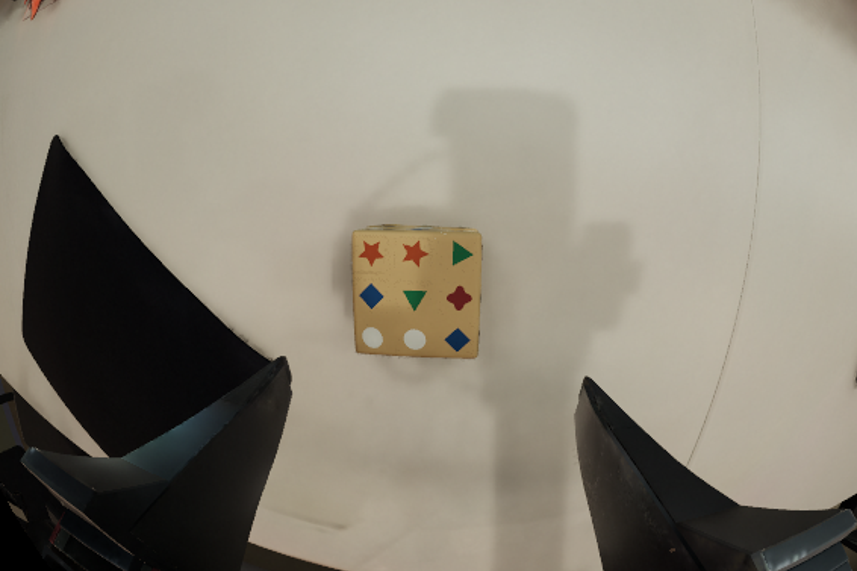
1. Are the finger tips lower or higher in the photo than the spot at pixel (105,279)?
lower
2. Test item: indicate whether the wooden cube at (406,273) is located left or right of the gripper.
left
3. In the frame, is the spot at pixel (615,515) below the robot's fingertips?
yes
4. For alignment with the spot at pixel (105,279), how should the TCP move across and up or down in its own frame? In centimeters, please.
left by 29.9 cm, down by 2.7 cm
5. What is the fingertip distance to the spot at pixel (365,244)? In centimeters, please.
7.6 cm
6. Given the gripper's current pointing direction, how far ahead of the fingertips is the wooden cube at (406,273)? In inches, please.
2.5 in
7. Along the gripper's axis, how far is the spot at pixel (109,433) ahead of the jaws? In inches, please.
1.8 in
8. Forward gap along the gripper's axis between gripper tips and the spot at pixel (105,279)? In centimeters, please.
10.1 cm
